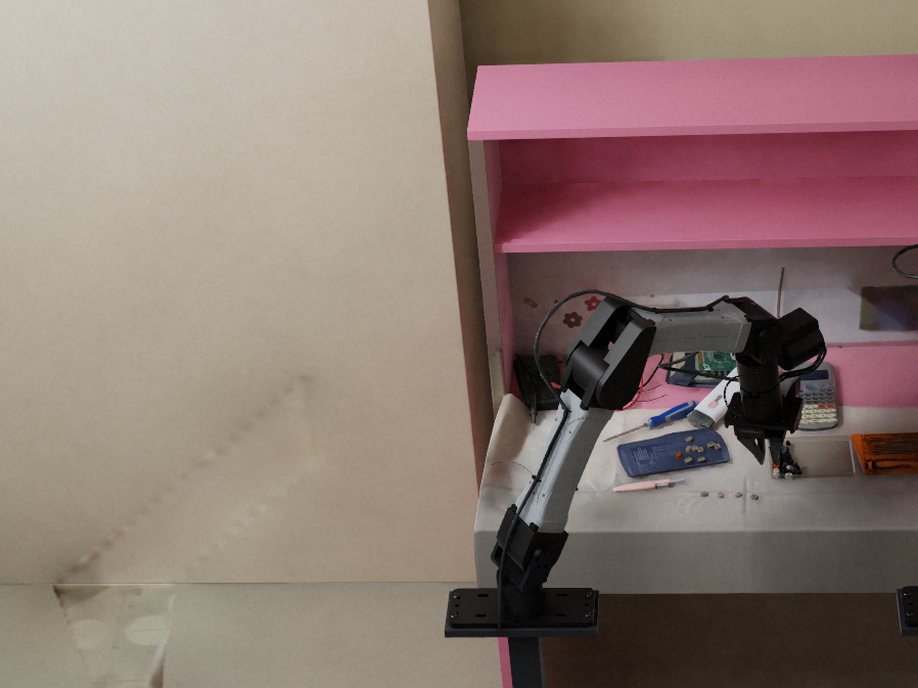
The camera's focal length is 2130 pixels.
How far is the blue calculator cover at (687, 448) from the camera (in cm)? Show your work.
True size ≈ 16.3 cm
Endpoints: (619, 460), (725, 443)
Size in pixels = √((725 − 619)² + (460 − 443)²) = 107 px
Depth = focal length × true size ÷ size in pixels = 2130 × 16.3 ÷ 107 = 324.5 cm
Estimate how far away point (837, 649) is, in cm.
362.4
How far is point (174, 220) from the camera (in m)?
3.408
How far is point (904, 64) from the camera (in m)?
3.080
